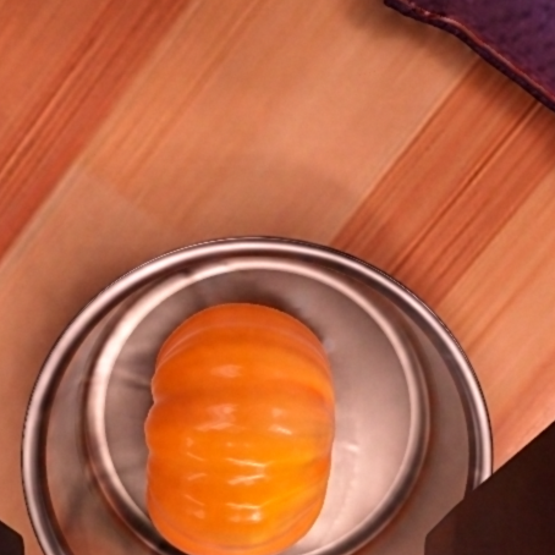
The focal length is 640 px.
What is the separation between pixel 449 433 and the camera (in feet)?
0.49

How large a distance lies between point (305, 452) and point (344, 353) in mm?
32

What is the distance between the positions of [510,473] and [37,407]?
0.10 meters

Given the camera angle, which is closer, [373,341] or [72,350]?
[72,350]

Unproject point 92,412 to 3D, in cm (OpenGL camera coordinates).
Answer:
(-4.6, -3.4, -15.8)

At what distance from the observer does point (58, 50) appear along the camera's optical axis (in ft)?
0.48

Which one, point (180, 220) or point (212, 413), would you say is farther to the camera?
point (180, 220)

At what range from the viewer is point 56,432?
0.460 ft

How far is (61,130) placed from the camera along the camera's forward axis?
15.0cm

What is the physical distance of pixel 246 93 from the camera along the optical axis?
150mm

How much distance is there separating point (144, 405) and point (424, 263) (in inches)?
3.05

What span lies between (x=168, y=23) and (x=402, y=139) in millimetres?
61

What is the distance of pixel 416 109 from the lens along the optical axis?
0.15m

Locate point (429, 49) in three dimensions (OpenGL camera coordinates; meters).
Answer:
(0.035, 0.053, -0.150)

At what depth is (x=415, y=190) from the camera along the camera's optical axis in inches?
6.11

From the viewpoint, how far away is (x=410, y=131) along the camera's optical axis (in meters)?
0.15
